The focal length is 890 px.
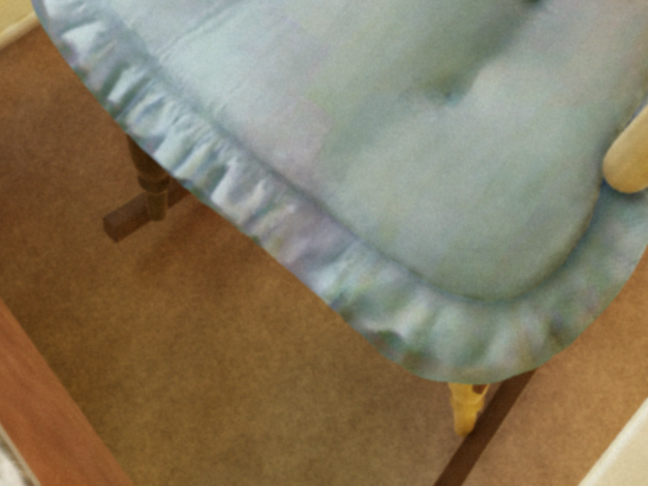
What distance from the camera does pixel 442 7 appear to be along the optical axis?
2.021 ft

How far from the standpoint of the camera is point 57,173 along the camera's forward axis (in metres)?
1.142

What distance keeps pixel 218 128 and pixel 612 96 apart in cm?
26.5

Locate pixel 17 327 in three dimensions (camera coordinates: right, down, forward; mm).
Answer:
(-230, 64, 694)

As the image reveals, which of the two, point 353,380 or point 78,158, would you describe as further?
point 78,158

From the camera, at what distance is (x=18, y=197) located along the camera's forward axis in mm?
1135

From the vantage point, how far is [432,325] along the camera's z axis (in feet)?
1.805

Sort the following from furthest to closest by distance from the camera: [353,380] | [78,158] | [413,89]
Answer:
[78,158] > [353,380] > [413,89]

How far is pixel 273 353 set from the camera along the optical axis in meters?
1.024

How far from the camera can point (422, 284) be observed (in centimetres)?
55.7

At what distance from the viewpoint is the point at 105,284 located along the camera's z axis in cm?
107.8

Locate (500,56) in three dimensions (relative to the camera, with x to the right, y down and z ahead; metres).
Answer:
(0.120, -0.127, 0.599)

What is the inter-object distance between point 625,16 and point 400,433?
538 millimetres

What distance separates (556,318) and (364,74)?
0.207 meters

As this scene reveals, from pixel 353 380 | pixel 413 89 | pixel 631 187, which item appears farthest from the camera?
pixel 353 380

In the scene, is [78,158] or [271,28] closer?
[271,28]

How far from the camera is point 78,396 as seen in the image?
1.031m

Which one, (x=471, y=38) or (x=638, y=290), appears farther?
(x=638, y=290)

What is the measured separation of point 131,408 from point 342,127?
0.552 meters

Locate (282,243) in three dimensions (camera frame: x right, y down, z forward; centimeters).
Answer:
(-2.7, 0.0, 57.9)

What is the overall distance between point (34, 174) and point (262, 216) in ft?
2.130

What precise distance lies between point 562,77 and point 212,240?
0.588 metres

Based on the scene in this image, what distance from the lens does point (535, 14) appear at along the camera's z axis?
613mm
